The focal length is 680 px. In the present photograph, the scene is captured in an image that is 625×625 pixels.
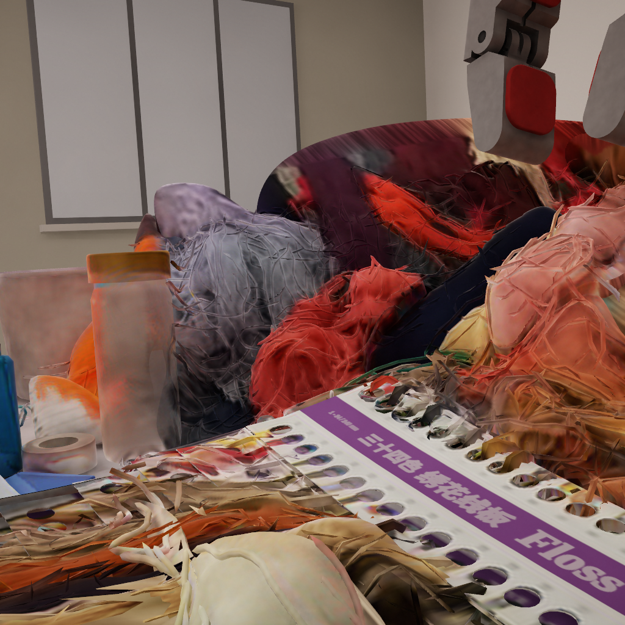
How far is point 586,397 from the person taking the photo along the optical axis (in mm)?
316

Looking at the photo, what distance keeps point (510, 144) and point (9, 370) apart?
0.349 m

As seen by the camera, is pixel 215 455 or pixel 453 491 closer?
pixel 453 491

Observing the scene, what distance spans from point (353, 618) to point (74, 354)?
522mm

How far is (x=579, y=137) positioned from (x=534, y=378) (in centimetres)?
47.2

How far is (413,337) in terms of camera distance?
1.736ft

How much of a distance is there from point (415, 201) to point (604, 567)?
46.1 cm

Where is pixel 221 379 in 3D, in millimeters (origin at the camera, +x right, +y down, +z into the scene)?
(-74, 55, 553)

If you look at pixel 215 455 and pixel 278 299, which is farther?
pixel 278 299

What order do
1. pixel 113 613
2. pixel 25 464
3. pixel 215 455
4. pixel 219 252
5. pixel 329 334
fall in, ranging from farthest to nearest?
pixel 219 252
pixel 329 334
pixel 25 464
pixel 215 455
pixel 113 613

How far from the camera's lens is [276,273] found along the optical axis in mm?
585

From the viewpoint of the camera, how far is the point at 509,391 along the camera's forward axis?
1.001 feet

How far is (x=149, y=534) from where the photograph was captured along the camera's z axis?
245mm

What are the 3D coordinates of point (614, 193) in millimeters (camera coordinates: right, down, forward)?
(298, -117, 671)

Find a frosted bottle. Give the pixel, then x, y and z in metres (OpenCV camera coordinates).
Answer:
(132, 339), at (-0.122, 0.018, 0.460)

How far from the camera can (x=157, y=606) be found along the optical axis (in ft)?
0.606

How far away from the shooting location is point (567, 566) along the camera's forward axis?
0.705ft

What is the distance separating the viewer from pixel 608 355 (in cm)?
35.0
